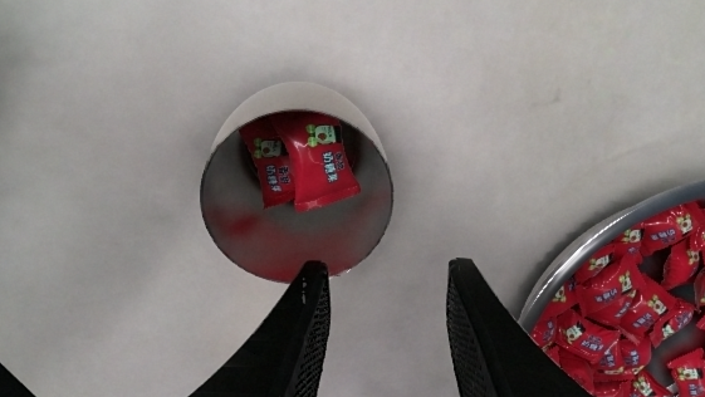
What's the distance from my viewpoint to the red candy @ (664, 328)? Report lengths in m. A rough figure will do.
Answer:
The camera is 0.28 meters from the red candy @ (664, 328).
How far are pixel (568, 357) and the red candy @ (664, 328) from each other? Report lengths in m. A rough figure will do.
Answer:
That's roughly 0.07 meters.
Please report the distance between the lens and pixel (366, 229). Report lengths in m. A rough figure will do.
Answer:
0.18 meters from the camera.
how far away is pixel (256, 348) from the camera in this shot
Report lengths in m. A rough figure will do.
Answer:
Pixel (256, 348) sits about 0.09 meters away.
Can you estimate how far pixel (366, 229) is from pixel (476, 354)? Report lengths in m. A rough figure will do.
Answer:
About 0.09 meters, straight-line.
